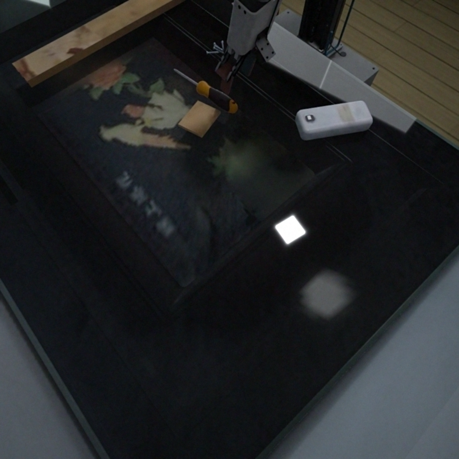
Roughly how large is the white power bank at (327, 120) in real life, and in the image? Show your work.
True span ≈ 15.5 cm
Edge pixels: (297, 126), (370, 114)
Apparent span = √((370 - 297)² + (126 - 114)²) = 74 px
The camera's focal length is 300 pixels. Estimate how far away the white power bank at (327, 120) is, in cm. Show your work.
Distance from the camera = focal length · true span / apparent span = 300 · 15.5 / 74 = 62.8 cm
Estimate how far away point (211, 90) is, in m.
0.66
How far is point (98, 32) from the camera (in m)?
0.75
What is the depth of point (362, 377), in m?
0.46
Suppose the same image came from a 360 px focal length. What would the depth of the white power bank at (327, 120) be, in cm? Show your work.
Distance from the camera = focal length · true span / apparent span = 360 · 15.5 / 74 = 75.4 cm
